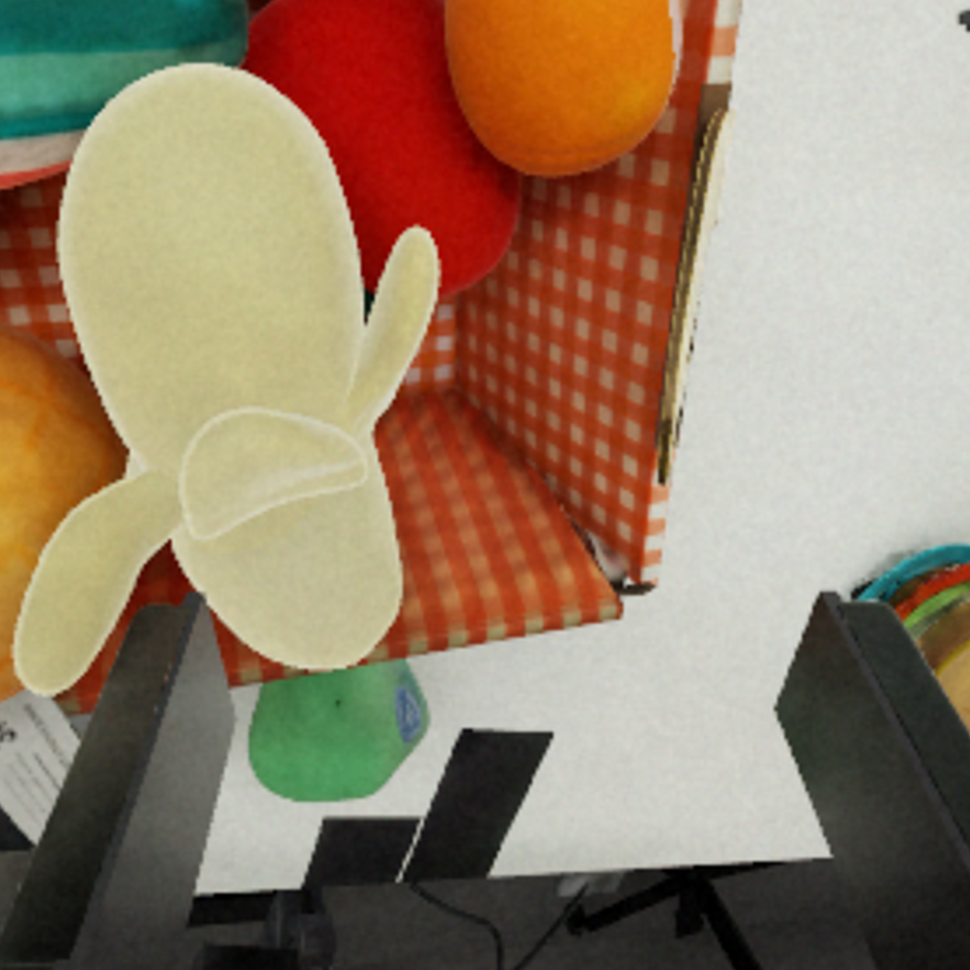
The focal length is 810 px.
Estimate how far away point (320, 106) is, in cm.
16.2
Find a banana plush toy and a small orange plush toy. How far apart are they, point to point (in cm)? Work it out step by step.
Banana plush toy: pixel (232, 379), depth ≈ 13.8 cm
Small orange plush toy: pixel (551, 5), depth ≈ 13.4 cm
Difference in the image plane ≈ 8.2 cm
Depth difference = 13.8 - 13.4 = 0.4 cm
Total distance = √(difference in the image plane² + depth difference²) = √(8.2² + 0.4²) = 8.2 cm
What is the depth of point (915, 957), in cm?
6.9
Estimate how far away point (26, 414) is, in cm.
15.4
